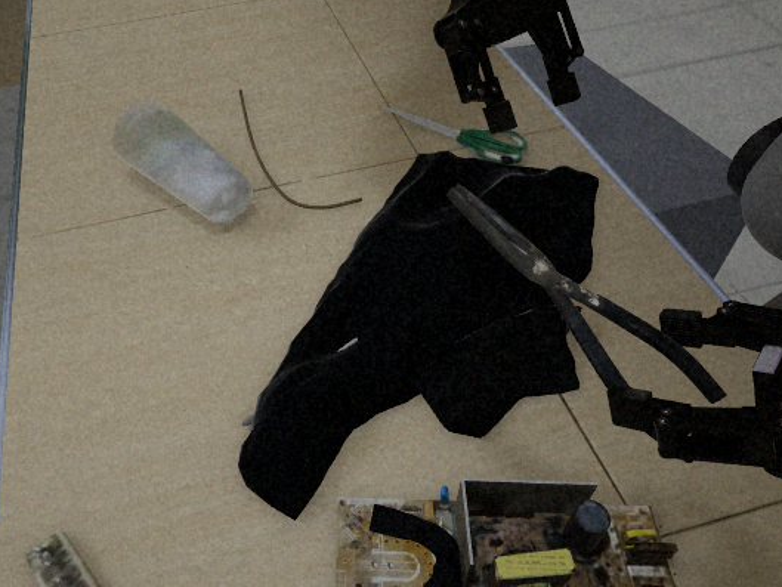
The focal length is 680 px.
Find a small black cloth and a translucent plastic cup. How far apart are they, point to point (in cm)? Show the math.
Small black cloth: at (481, 368), depth: about 51.6 cm
Translucent plastic cup: at (212, 178), depth: about 62.6 cm
Offset in the image plane: about 27.2 cm
Depth offset = 62.6 - 51.6 = 11.0 cm
Distance = sqrt(offset in the image plane^2 + depth offset^2) = sqrt(27.2^2 + 11.0^2) = 29.3 cm
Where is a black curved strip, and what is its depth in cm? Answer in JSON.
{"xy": [426, 530], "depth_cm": 43.9}
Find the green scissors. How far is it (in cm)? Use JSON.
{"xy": [485, 138], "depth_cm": 71.8}
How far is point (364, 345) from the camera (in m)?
0.526
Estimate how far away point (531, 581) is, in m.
0.388
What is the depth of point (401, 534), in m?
0.439
